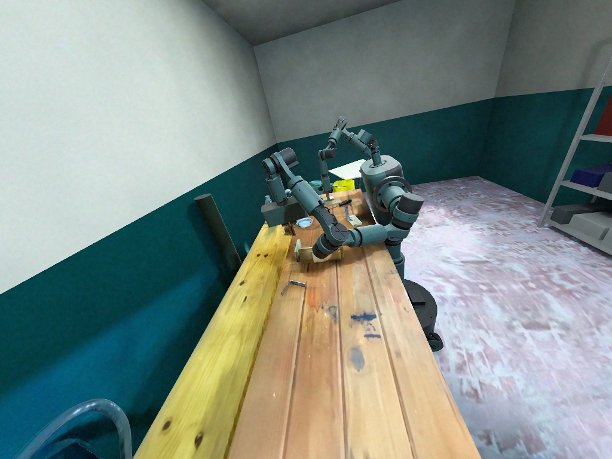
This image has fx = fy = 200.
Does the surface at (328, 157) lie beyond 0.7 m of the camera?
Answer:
Yes.
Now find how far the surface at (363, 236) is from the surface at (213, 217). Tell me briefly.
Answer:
Estimated: 1.202 m.
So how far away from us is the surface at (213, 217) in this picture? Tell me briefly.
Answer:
Maybe 1.456 m.
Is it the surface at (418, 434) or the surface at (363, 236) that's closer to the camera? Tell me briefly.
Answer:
The surface at (418, 434), it seems.
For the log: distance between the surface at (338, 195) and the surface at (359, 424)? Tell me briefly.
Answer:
~1.262 m
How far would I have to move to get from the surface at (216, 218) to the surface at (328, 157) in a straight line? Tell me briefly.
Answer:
About 0.926 m apart.
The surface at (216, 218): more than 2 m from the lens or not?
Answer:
No.
